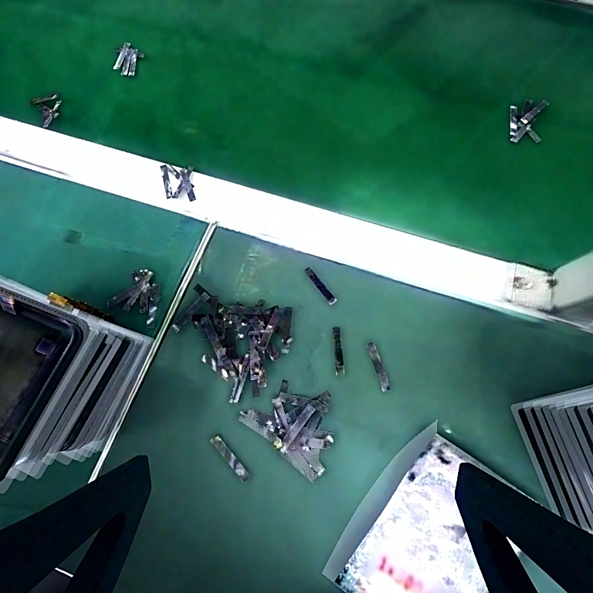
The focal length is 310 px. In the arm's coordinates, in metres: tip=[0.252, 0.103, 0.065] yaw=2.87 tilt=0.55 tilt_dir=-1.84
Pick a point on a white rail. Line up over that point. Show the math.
White rail: at (102, 173)
Going straight down, the gripper lands at: (300, 422)
Error right in the picture ~ -0.222 m
Error up in the picture ~ 0.251 m
Picture right, in the arm's axes = (cos(yaw), sin(yaw)) = (cos(2.87), sin(2.87)) = (-0.963, 0.268)
Picture up, in the arm's axes = (-sin(yaw), cos(yaw)) = (-0.268, -0.963)
Move = error right * picture right + error up * picture up = -0.222 * (-0.963, 0.268) + 0.251 * (-0.268, -0.963) = (0.147, -0.301) m
Target = tip + move = (0.252, 0.103) + (0.147, -0.301) = (0.399, -0.198) m
Distance to move = sqrt(0.147**2 + (-0.301)**2) = 0.335 m
Lined up already (within 0.02 m)? 0.335 >= 0.02, so no
